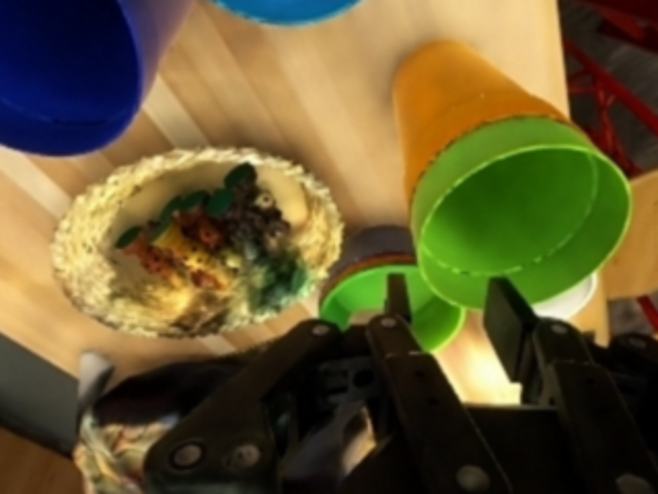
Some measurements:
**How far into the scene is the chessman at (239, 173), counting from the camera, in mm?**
338 mm.

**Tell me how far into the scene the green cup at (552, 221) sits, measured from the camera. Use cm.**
21.6 cm.

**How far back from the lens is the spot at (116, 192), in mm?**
350 mm.

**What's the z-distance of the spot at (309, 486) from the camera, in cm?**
45.2 cm.

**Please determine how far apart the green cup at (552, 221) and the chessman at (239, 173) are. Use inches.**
8.8 in.

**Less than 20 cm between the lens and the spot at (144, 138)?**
No.

